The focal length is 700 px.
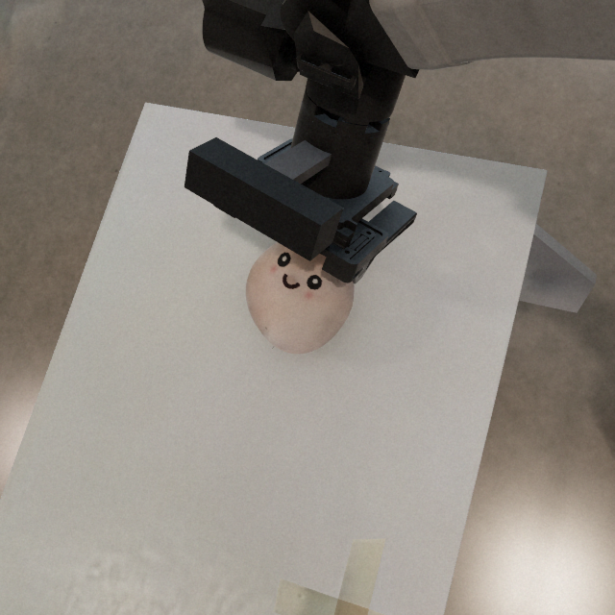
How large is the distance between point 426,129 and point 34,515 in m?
1.100

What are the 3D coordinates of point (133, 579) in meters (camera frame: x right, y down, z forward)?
(-0.145, 0.226, 0.580)

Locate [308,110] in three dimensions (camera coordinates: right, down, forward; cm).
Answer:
(0.1, -12.1, 42.6)

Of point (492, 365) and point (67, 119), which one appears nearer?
point (492, 365)

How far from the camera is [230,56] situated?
42.8 cm

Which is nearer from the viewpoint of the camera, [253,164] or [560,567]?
[253,164]

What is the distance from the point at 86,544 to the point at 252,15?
0.448 metres

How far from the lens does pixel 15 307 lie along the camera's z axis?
5.028 ft

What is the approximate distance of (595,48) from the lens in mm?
278

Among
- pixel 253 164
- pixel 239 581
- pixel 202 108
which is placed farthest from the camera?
pixel 202 108

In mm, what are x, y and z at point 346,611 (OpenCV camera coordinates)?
(30, 235, 539)

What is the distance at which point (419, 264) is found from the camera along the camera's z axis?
23.50 inches

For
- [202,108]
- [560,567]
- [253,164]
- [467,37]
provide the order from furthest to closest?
[202,108], [560,567], [253,164], [467,37]

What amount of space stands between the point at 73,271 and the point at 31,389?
0.876 feet

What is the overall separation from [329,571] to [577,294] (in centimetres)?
51.4

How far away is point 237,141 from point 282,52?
0.261 meters

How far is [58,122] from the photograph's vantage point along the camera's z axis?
1635 mm

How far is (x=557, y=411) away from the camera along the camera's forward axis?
1243 mm

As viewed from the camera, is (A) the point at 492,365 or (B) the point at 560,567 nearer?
(A) the point at 492,365

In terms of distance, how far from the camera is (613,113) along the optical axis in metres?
1.359

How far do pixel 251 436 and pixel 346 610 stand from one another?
0.510 ft

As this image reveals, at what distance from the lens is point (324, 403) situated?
1.916 ft

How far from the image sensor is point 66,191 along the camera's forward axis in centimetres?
158.1
